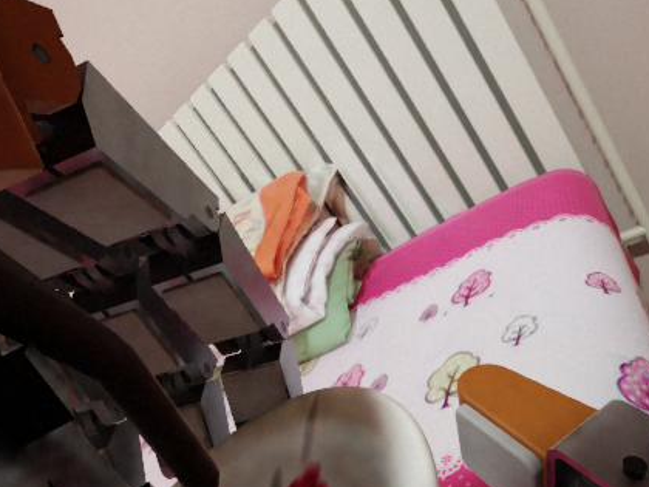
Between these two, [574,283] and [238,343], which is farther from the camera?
[574,283]

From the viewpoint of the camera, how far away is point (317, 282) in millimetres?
900

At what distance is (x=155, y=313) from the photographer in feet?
0.57

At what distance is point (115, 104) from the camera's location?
12.7cm

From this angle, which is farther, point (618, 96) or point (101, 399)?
point (618, 96)

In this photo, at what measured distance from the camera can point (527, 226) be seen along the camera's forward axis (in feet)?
2.57

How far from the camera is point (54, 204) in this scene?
12.5cm

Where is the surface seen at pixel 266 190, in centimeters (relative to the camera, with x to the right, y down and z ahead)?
(-13.9, -11.8, 107.3)

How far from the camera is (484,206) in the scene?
3.272 feet

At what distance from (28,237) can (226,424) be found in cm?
11.7

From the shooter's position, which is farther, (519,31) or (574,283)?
(519,31)

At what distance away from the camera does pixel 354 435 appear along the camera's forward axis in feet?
0.48

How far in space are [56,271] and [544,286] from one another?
0.60 m

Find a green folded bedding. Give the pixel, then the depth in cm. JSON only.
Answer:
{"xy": [342, 265], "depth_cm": 98.1}

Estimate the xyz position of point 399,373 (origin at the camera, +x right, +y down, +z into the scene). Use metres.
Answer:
(0.107, 0.190, 0.636)

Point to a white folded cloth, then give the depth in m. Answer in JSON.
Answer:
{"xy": [309, 288], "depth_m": 0.883}

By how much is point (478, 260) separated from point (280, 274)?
365mm

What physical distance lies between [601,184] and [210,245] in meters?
1.14

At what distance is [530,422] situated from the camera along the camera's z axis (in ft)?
0.33
